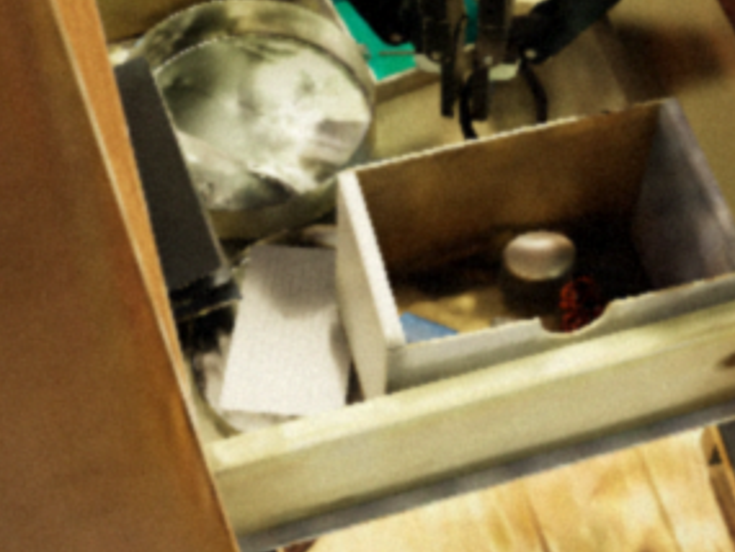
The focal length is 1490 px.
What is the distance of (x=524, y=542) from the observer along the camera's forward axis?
1.650 m

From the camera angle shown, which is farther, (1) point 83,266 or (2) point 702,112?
(2) point 702,112

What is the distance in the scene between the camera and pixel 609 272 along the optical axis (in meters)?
0.658

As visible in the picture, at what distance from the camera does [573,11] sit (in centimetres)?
62.1

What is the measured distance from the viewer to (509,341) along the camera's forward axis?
56.6cm

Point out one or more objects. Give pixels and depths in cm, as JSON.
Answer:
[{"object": "round metallic tin", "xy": [527, 277], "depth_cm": 64.1}, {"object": "white card", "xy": [290, 300], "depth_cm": 66.4}]

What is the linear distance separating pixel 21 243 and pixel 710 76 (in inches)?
14.43

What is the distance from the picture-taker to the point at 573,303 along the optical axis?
63.4 centimetres

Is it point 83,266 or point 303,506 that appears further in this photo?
point 303,506

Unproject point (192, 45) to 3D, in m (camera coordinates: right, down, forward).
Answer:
(-0.089, -0.118, 0.759)

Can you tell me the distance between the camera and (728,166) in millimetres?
646

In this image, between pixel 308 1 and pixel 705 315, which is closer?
pixel 705 315

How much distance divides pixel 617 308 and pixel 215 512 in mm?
171

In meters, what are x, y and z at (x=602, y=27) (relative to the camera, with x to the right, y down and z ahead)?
(0.116, -0.123, 0.753)

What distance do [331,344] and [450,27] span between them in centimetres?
14.5

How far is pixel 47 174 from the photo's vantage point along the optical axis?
0.345 meters

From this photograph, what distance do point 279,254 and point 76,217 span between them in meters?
0.319

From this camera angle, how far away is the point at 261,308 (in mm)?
662
